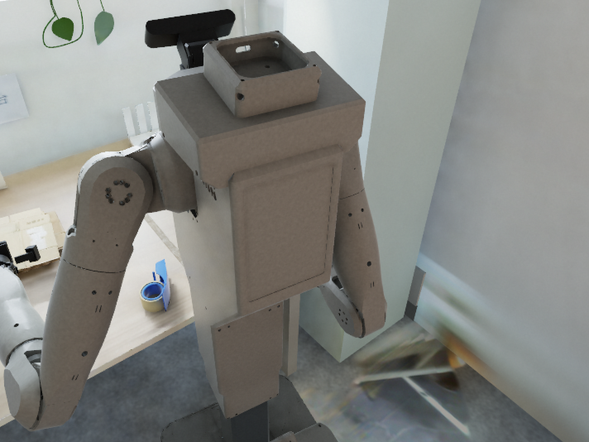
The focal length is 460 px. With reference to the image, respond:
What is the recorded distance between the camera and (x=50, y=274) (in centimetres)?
148.7

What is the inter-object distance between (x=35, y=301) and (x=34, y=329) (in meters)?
0.530

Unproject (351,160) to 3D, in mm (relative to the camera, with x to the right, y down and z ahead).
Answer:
(113, -124, 940)

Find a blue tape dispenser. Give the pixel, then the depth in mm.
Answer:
(158, 304), 1366 mm

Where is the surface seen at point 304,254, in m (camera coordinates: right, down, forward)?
(0.016, 0.055, 0.774)

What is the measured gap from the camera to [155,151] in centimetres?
77.2

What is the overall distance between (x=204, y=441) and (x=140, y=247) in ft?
2.256

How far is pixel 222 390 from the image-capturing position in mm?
1177

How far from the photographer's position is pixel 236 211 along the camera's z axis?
0.641 metres

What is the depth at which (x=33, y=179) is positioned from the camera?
1.924 meters

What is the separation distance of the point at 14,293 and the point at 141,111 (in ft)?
4.256

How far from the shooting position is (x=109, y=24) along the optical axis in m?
1.966

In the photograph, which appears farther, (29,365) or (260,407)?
(260,407)

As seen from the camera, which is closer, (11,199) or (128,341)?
(128,341)

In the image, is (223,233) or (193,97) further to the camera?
(223,233)

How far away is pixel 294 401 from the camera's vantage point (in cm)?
169.9

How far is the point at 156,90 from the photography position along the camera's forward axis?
2.087 feet

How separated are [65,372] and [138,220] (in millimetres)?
292
